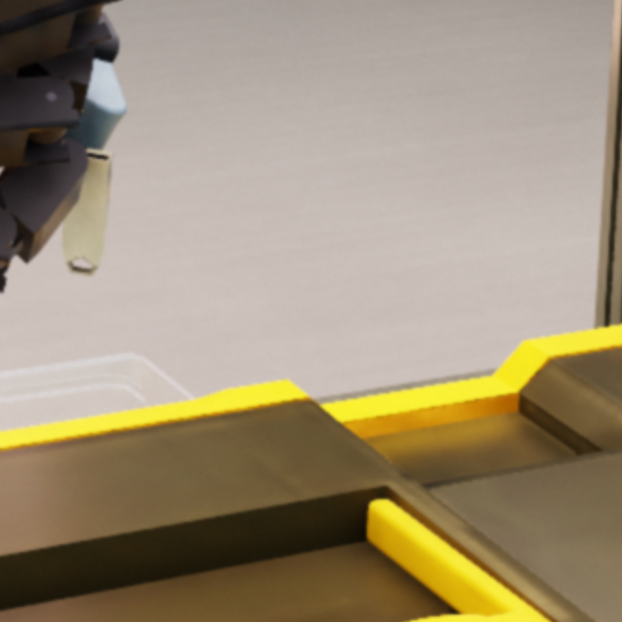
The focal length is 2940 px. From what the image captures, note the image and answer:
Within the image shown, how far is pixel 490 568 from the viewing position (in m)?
0.622

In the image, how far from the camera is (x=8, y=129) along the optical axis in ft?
2.272

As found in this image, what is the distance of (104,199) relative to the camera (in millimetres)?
745

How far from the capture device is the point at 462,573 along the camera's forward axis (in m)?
0.624

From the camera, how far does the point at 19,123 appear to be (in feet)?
2.274

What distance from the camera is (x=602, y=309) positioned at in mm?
2385

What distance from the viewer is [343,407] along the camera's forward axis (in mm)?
724

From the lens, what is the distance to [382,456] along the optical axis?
2.218 feet

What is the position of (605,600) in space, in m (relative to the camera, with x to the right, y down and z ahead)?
(0.062, 0.061, 0.622)

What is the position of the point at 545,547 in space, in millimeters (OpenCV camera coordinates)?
(51, 51, 642)

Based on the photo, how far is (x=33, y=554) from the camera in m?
0.625

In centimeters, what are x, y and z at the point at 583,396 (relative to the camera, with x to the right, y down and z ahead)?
(6.6, 2.1, 72.0)
